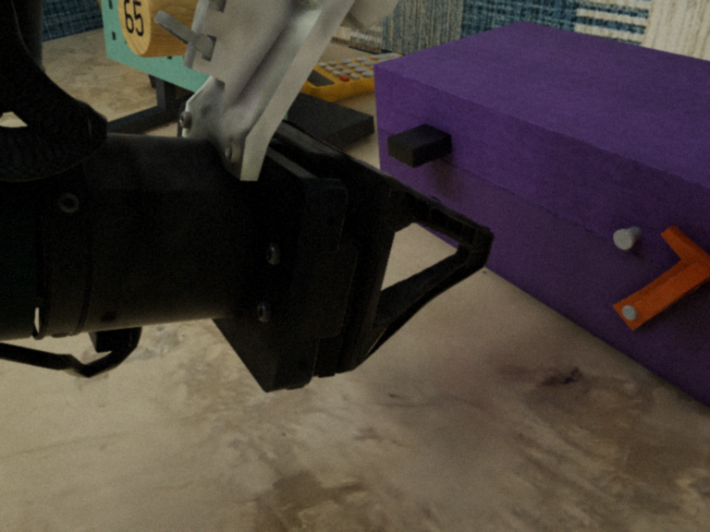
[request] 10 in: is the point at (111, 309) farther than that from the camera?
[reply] no
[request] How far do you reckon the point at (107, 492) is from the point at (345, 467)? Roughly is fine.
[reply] 4 in
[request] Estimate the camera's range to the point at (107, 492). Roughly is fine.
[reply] 10 in.
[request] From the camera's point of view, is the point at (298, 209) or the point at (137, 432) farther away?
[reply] The point at (137, 432) is further away.
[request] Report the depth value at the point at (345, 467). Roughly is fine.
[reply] About 10 in from the camera.
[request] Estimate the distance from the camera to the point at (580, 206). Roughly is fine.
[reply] The camera is 11 in from the point at (580, 206).
